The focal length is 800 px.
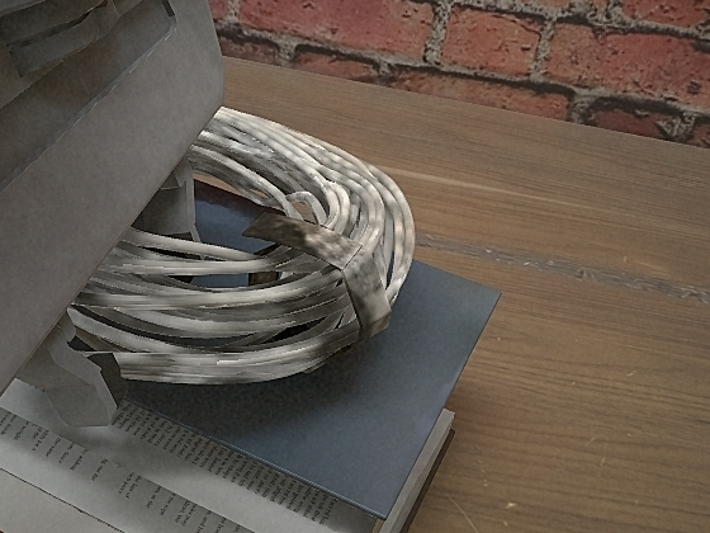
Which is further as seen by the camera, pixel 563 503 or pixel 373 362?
pixel 563 503

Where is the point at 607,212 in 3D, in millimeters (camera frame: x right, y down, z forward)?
(207, -44, 660)

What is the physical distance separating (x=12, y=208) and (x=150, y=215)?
0.11 metres

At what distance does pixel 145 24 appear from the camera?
0.902 feet

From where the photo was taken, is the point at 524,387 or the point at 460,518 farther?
the point at 524,387

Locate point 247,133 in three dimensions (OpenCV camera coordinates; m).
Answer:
(-0.053, -0.065, 0.394)

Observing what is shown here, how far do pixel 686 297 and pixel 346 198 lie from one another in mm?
344

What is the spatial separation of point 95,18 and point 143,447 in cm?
17.2

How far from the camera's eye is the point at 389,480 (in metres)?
0.29

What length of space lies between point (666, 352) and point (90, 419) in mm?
393

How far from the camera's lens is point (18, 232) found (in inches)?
7.79

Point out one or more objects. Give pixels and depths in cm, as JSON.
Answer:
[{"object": "coiled cable", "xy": [282, 155], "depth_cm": 36.9}]

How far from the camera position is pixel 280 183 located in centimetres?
39.9

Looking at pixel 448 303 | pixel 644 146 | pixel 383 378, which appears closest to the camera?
pixel 383 378

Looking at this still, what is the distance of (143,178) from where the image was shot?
10.15 inches

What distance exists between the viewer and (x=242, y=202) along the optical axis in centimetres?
42.4

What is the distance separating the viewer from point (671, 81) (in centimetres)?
77.2

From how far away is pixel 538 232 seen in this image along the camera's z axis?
2.027 feet
